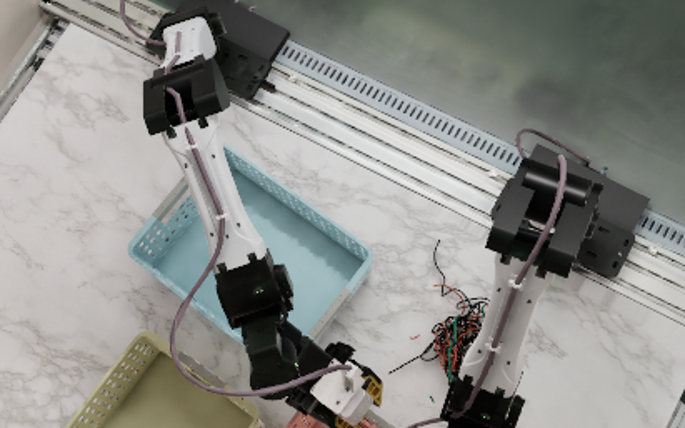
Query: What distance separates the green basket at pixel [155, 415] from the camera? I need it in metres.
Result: around 1.47 meters
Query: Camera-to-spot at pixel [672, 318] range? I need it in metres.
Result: around 1.41 meters
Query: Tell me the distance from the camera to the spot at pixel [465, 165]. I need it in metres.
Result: around 1.54 meters
